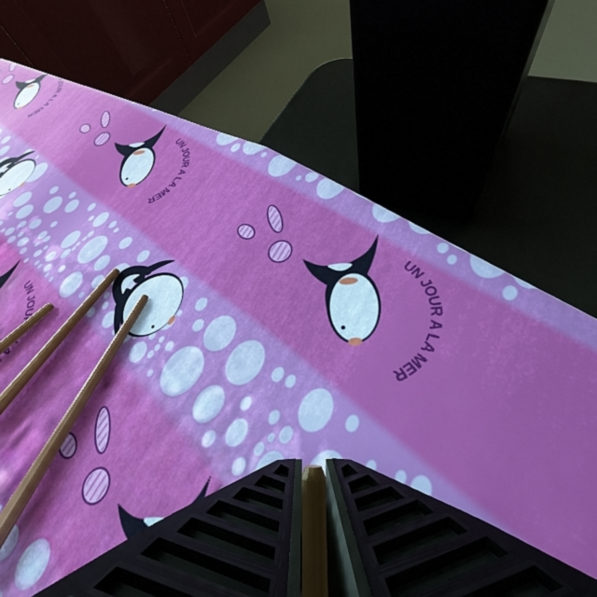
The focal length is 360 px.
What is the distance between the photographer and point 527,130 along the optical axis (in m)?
0.493

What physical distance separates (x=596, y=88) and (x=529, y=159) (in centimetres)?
17.0

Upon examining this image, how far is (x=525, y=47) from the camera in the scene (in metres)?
0.266

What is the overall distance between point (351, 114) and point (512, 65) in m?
0.333

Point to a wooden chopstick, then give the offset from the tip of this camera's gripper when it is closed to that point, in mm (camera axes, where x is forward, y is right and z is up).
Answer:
(70, 417), offset (113, -113, -17)

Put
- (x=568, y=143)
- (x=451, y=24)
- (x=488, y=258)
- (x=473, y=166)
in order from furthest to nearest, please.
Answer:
(x=568, y=143), (x=488, y=258), (x=473, y=166), (x=451, y=24)

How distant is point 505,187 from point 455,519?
1.674 feet

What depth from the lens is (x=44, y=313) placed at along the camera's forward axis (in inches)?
8.24

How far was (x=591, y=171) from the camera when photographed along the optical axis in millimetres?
442

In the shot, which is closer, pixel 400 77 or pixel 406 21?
pixel 406 21

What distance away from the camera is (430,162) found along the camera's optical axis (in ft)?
1.273

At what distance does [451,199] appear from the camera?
0.417 metres

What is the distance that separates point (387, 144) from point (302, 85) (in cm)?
34.0

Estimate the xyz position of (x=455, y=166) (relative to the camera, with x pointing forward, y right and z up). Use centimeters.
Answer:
(37.7, 16.7, 14.0)

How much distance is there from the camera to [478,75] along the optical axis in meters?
0.293

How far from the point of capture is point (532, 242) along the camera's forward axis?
0.412m

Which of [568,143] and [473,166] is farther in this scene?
[568,143]

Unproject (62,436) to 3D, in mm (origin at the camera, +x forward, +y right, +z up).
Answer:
(170, -113, -66)
